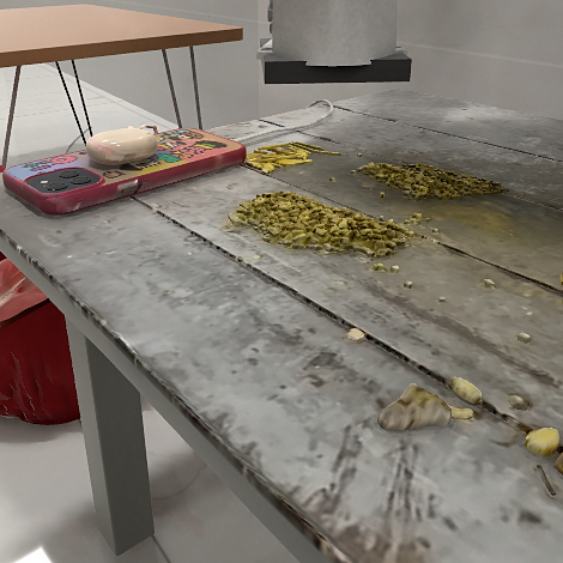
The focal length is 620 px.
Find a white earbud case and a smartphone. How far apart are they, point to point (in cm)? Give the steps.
White earbud case: at (100, 147), depth: about 40.0 cm
Smartphone: at (54, 175), depth: about 39.3 cm
Gap across the image: about 3.3 cm
Depth gap = 40.0 - 39.3 = 0.7 cm
Total distance = sqrt(gap across the image^2 + depth gap^2) = sqrt(3.3^2 + 0.7^2) = 3.4 cm
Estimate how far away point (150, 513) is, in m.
0.51
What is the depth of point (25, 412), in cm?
63.4
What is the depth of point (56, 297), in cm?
29.8
